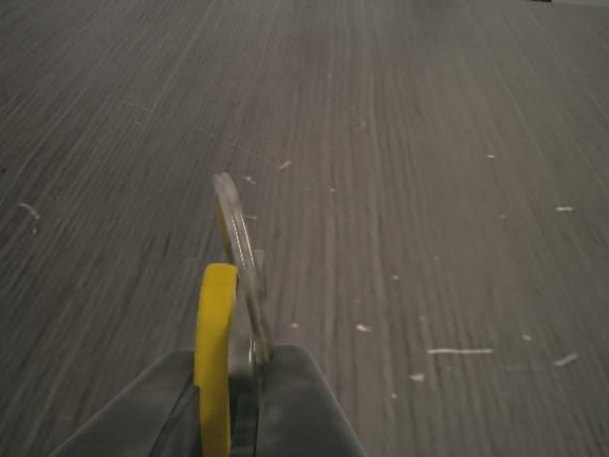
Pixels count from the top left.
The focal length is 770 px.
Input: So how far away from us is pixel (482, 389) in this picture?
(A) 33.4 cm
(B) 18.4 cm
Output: B
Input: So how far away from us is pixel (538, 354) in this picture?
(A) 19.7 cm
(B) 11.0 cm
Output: A
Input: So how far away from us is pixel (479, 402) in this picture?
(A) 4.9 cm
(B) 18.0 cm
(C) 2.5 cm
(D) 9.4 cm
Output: B
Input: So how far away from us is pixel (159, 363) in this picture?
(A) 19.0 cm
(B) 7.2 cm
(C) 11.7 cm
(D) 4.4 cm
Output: B
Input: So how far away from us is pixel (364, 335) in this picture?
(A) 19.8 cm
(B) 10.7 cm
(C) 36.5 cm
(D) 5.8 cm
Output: A
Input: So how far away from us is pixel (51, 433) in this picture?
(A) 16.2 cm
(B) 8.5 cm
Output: A
